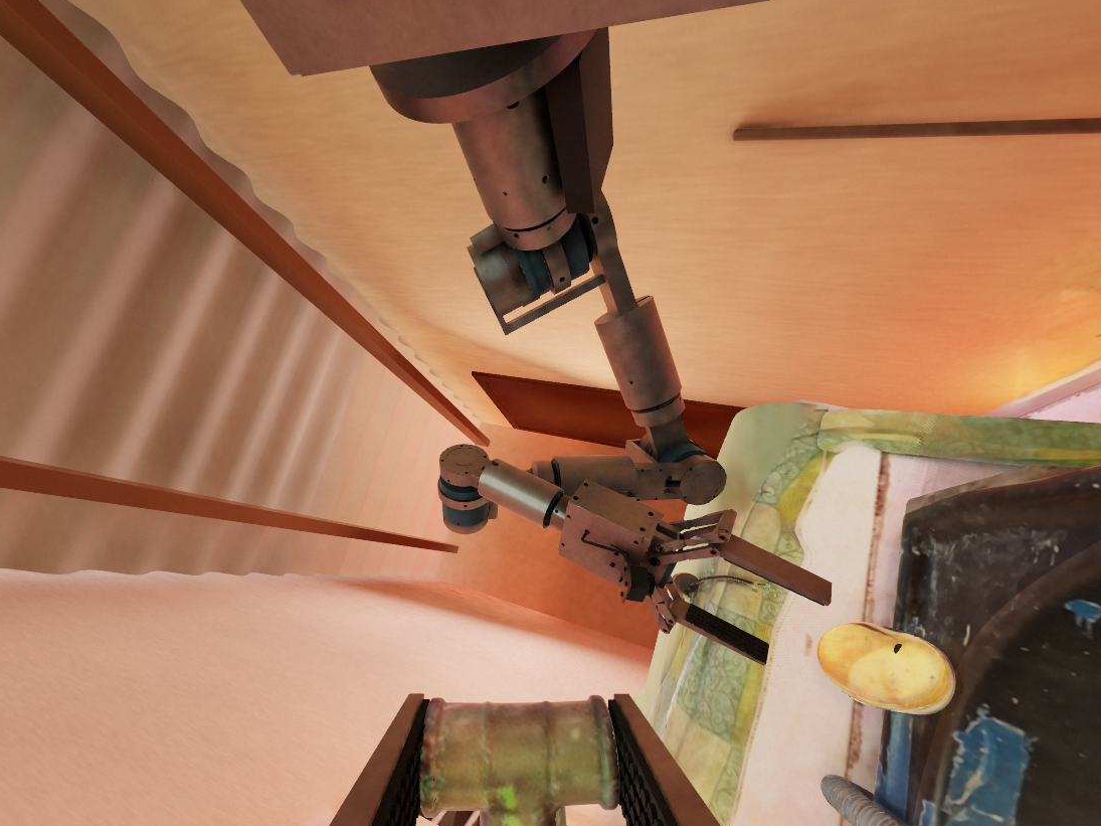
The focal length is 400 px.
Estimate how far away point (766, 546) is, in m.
0.54
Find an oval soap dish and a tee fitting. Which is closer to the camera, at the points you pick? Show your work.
Oval soap dish: pixel (875, 675), depth ≈ 36.9 cm
Tee fitting: pixel (521, 798), depth ≈ 10.1 cm
Compare the depths: 10.1 < 36.9
Closer to the camera: tee fitting
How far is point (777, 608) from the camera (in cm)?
52.2
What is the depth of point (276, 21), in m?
0.23
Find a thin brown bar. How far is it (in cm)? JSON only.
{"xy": [960, 131], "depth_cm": 65.8}
